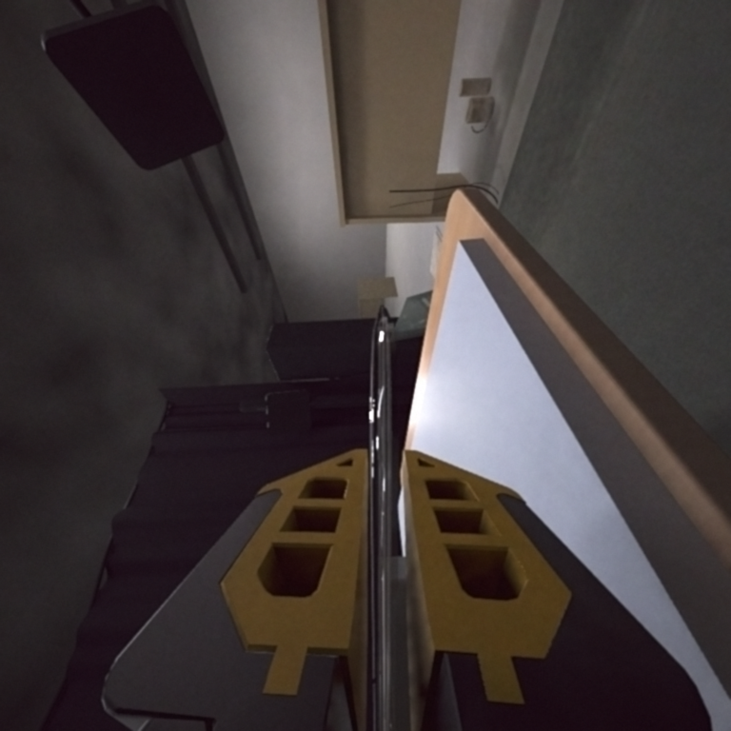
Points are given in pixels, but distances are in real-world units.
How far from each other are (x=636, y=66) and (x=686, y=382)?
737 mm

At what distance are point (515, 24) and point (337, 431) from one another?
2.095 meters

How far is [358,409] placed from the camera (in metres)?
1.904

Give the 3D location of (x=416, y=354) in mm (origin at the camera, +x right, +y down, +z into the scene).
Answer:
(335, -72, 1746)

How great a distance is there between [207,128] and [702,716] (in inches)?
44.08

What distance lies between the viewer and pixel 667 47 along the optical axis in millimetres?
556

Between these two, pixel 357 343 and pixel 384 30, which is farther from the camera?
pixel 357 343

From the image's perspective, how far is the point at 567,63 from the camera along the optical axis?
814mm

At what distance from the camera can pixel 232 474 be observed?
5.380ft

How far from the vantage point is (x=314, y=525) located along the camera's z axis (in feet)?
0.199

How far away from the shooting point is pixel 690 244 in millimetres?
535

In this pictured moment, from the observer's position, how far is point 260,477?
1633 mm

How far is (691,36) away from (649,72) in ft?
0.252

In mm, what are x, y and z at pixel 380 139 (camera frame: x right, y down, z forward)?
(61, -935, 1098)

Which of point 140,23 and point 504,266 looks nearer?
point 504,266

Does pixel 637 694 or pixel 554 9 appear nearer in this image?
pixel 637 694

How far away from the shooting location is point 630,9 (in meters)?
0.626

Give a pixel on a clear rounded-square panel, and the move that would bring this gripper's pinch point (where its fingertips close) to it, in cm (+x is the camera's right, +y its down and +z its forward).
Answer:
(384, 574), offset (-0.1, 3.1, -1.3)
